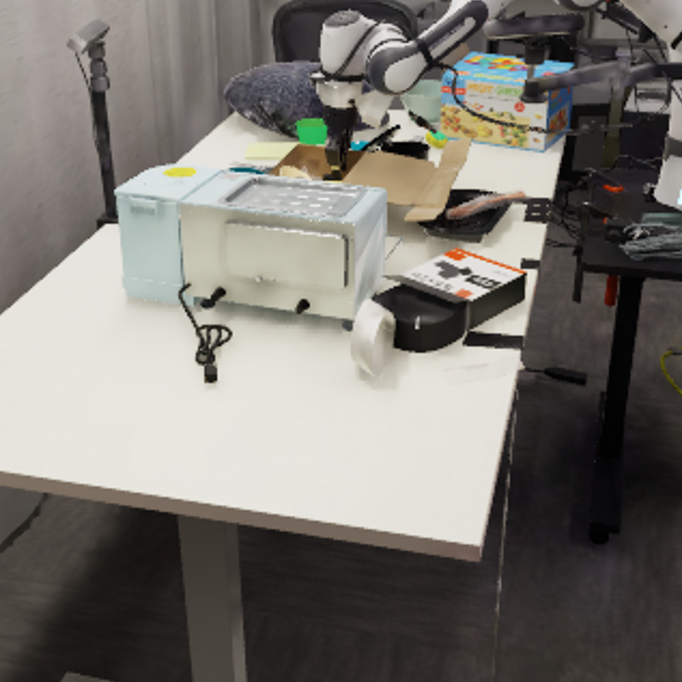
| the light blue toaster oven seen at (345, 235) or the brown cardboard box seen at (379, 168) nearer camera | The light blue toaster oven. |
| the spot at (140, 207) depth from viewpoint | 187 cm. |
| d(the brown cardboard box seen at (379, 168), the spot at (196, 637)) | 102 cm. |
| dist the spot at (67, 214) to the light blue toaster oven seen at (345, 235) | 114 cm. |
| farther from viewpoint the spot at (254, 381) vs the spot at (35, 502) | The spot at (35, 502). |
| farther one between the spot at (196, 637) and the spot at (356, 487) | The spot at (196, 637). |
